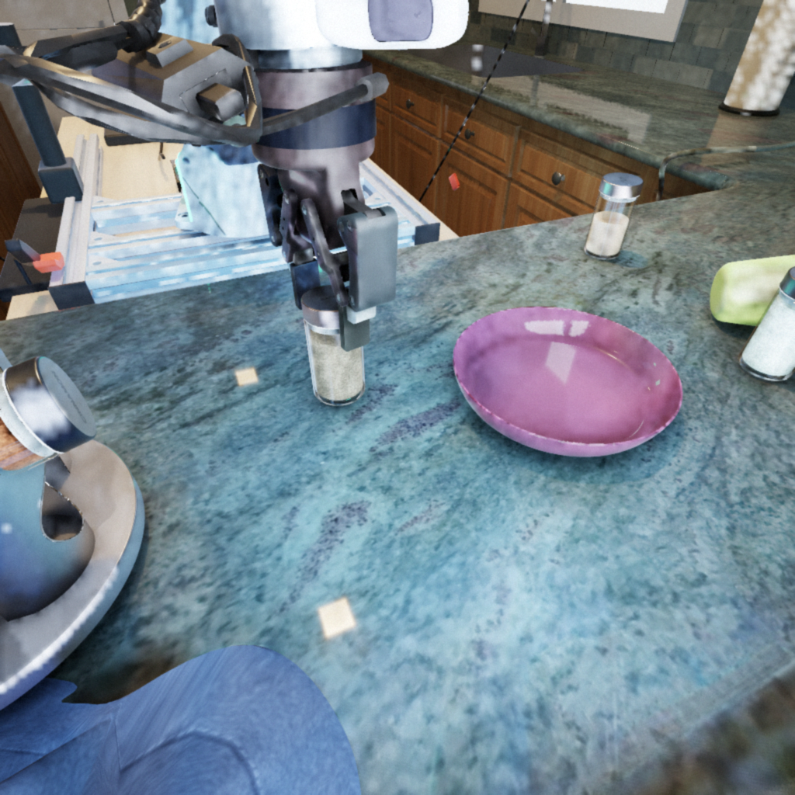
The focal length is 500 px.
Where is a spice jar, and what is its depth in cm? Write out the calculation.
Position in the image: (616, 223)
Edges: (600, 259), (617, 198)
Span in the image = √((617 − 600)² + (259 − 198)²) = 63 px
Actual span ≈ 7.2 cm
Depth = focal length × actual span ÷ span in the image = 500 × 7.2 ÷ 63 = 57.1 cm
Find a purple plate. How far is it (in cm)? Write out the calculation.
Position in the image: (594, 411)
Edges: (452, 359), (680, 405)
Span in the image = √((680 − 452)² + (405 − 359)²) = 233 px
Actual span ≈ 18.3 cm
Depth = focal length × actual span ÷ span in the image = 500 × 18.3 ÷ 233 = 39.3 cm
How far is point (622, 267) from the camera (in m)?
0.605
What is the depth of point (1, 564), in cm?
22.7
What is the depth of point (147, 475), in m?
0.356
